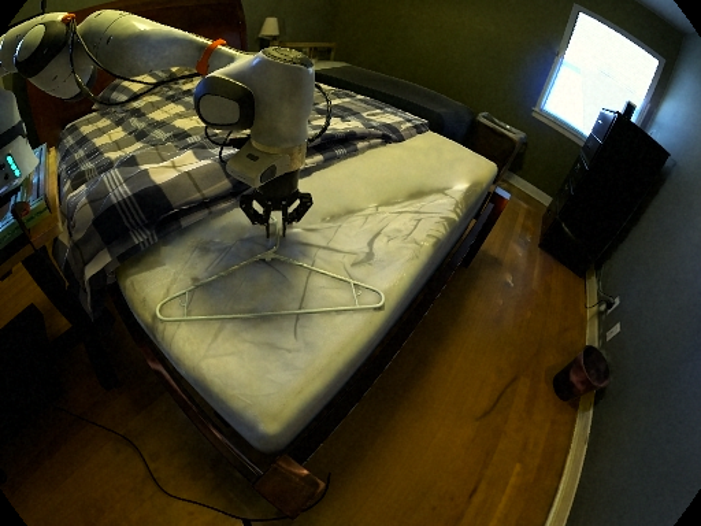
1. How far does the white hanger @ 270,256 sit from the waste bin @ 585,378? Tell me briefly.
Looks like 135.5 cm.
2. From where this photo was taken, how far away is the waste bin @ 585,378? Tell me briefly.
90.0 cm, roughly.
3. Please report the distance between the lens and the white hanger @ 270,256. Tell me briefly.
That's 53.0 cm.
4. Tell me the distance from the viewpoint to point 140,310. Tell me briefly.
It's roughly 41.5 cm from the lens.
5. How far off is point 504,326 from whoever took this picture? Tell me briefly.
Close to 131.8 cm.
6. For point 555,496 and point 327,388, whose distance to the camera is larger? Tell me briefly.
The more distant is point 555,496.
7. Find the depth of point 425,425. Tell me briefly.
It's about 93.4 cm away.
